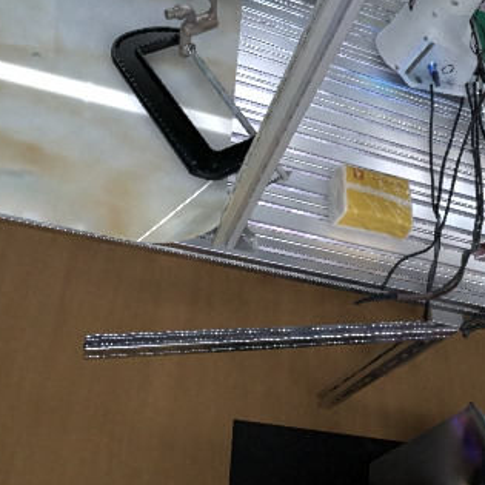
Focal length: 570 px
What is the width of the yellow tissue pack near (x=393, y=207)? Use inches. Return JSON.
=> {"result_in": 5.2}
From the camera, how far is the yellow tissue pack near (x=393, y=207)? Use inches. Return JSON.
=> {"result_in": 33.3}
